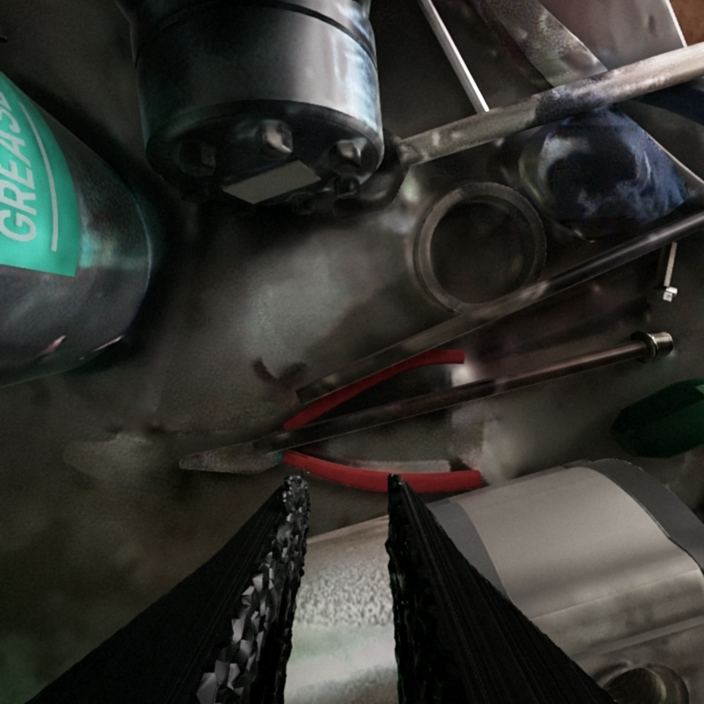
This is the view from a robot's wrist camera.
- distance camera to the hex flange bolt at (665,267): 18.2 cm.
- dist the combination spanner at (607,92) to the spot at pixel (314,155): 13.3 cm.
- camera depth of the blue rag at (582,162): 16.5 cm.
- Euclidean distance the hex flange bolt at (665,267) to the red handled pliers at (250,461): 22.1 cm.
- estimated depth of the spot at pixel (652,344): 18.0 cm.
- the long dark bolt at (424,403) camera depth: 17.8 cm.
- range to the small green capsule at (670,421): 17.1 cm.
- distance from camera to the red handled pliers at (250,461): 18.2 cm.
